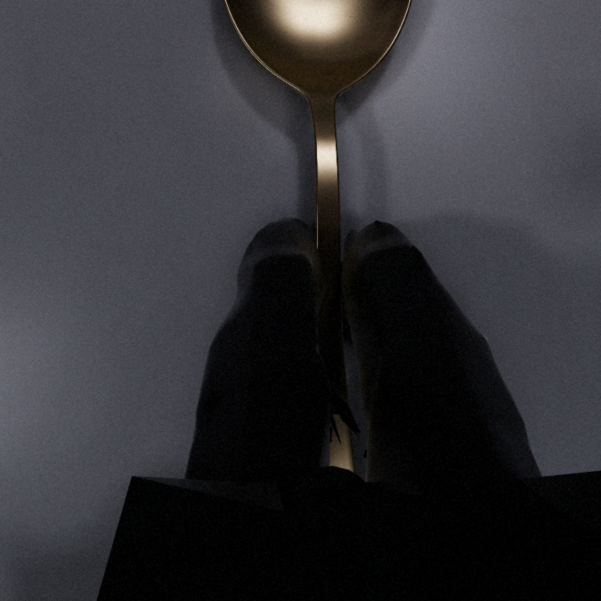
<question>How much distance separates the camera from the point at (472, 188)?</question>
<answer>around 11.5 centimetres</answer>
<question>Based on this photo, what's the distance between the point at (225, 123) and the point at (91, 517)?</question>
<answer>around 10.5 centimetres</answer>
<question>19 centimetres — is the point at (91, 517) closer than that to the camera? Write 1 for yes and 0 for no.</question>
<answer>1</answer>
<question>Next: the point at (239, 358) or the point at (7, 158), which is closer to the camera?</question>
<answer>the point at (239, 358)</answer>
